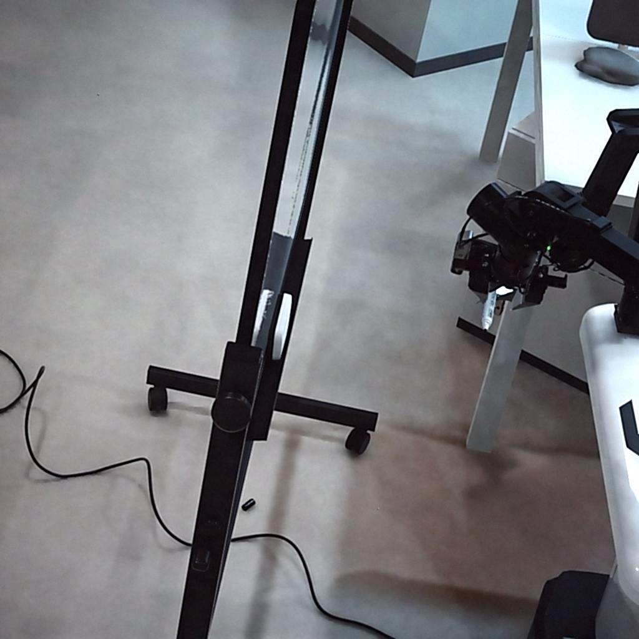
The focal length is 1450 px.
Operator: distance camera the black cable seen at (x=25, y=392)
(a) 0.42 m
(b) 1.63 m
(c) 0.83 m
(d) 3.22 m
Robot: d
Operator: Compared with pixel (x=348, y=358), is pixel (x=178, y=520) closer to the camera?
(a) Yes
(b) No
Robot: a
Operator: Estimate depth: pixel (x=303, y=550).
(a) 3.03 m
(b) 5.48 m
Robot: a
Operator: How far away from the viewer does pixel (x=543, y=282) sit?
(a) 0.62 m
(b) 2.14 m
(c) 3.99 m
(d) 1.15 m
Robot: b
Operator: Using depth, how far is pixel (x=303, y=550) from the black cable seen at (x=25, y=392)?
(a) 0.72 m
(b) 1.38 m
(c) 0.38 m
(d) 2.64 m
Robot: a
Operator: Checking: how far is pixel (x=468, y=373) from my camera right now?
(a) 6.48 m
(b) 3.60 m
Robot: b
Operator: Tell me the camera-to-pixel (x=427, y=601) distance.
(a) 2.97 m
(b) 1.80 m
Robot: a
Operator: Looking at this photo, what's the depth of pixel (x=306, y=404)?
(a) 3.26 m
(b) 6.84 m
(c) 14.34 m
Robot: a
